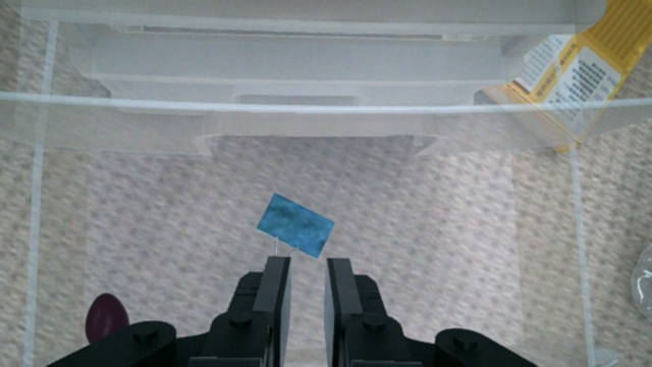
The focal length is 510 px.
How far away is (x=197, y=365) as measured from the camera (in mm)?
85

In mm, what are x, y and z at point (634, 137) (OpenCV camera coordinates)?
(198, -30, 330)

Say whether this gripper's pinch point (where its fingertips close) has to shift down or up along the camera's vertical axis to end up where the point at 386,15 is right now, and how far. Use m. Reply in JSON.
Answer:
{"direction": "up", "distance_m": 0.091}

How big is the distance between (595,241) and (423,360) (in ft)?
0.84

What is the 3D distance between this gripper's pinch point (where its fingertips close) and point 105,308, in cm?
9.6

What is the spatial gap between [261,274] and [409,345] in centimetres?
5.0

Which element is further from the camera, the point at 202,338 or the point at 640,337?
the point at 640,337

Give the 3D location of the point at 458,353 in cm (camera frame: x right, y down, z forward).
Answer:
(2.6, 3.3, 10.1)

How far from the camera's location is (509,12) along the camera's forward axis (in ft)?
0.60

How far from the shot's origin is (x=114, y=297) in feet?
0.67

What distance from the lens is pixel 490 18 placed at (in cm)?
18.3

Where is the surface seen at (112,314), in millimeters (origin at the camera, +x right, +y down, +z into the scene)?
(-83, 51, 198)

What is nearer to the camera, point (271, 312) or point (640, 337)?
point (271, 312)

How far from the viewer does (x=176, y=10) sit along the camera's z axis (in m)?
0.17

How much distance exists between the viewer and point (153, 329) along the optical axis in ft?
0.33

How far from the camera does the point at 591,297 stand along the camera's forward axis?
0.31m

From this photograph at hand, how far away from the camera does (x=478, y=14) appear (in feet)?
0.60

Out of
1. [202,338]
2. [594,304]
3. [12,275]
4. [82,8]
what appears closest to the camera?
[202,338]

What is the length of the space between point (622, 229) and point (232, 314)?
295 mm

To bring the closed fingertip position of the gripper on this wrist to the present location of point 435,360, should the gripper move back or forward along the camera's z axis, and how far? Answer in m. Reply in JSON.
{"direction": "back", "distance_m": 0.044}

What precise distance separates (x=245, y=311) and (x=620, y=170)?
29.9cm

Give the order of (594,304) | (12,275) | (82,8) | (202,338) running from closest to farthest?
1. (202,338)
2. (82,8)
3. (12,275)
4. (594,304)

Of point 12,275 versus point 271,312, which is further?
point 12,275

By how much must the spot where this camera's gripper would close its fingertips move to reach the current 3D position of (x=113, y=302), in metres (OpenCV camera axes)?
(-0.078, 0.014, 0.053)

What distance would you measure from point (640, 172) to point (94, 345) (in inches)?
13.30

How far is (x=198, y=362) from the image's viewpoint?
86 millimetres

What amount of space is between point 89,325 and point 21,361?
4.32 inches
